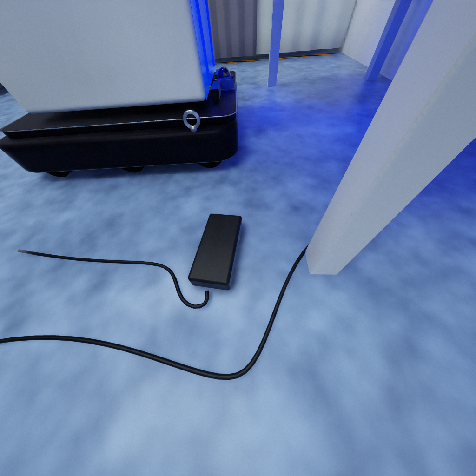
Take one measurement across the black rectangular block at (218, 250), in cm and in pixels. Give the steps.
Actual span: about 7.6 cm
Endpoints: (198, 247), (237, 254)
Span in pixels = sqrt((237 - 198)^2 + (254 - 247)^2) = 40 px
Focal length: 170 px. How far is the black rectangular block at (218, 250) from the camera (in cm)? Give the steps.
Depth = focal length * actual span / span in pixels = 170 * 7.6 / 40 = 32.3 cm
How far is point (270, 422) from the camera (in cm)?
21.2
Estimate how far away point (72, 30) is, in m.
0.35
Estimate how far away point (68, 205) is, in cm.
48.2
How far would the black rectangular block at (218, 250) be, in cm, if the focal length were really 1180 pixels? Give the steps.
Depth = focal length * actual span / span in pixels = 1180 * 7.6 / 40 = 224.2 cm
